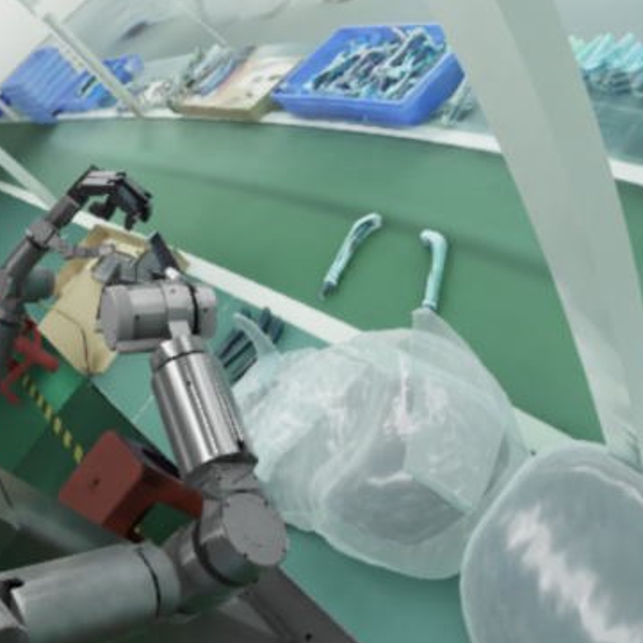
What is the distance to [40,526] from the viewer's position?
73.8 centimetres

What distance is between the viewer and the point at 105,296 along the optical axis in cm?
63.5

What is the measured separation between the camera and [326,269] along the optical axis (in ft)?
3.715

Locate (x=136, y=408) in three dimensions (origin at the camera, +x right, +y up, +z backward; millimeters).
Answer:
(-340, -156, -1165)

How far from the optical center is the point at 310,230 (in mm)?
1230

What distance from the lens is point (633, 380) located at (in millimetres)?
442

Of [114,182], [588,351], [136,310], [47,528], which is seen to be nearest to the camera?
[588,351]

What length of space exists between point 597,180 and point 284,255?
91.9cm

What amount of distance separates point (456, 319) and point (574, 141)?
0.616 metres

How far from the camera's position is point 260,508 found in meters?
0.555

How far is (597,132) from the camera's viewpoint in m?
0.320

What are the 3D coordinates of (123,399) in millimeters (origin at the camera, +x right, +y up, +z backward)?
(-375, -144, -1204)

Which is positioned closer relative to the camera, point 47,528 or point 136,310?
point 136,310

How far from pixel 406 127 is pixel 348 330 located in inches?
19.73

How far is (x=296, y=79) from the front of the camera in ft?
5.092

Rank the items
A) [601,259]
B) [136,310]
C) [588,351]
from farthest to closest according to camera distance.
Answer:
[136,310], [588,351], [601,259]

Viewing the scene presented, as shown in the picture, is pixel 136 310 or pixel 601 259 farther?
pixel 136 310

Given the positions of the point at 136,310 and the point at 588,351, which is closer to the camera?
the point at 588,351

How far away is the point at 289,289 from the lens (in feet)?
3.782

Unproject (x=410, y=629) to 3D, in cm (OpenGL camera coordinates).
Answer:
(10.3, -33.2, -65.8)

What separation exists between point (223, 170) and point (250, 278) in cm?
47.1

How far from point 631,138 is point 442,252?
0.367m

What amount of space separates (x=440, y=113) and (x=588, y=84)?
11.62 inches
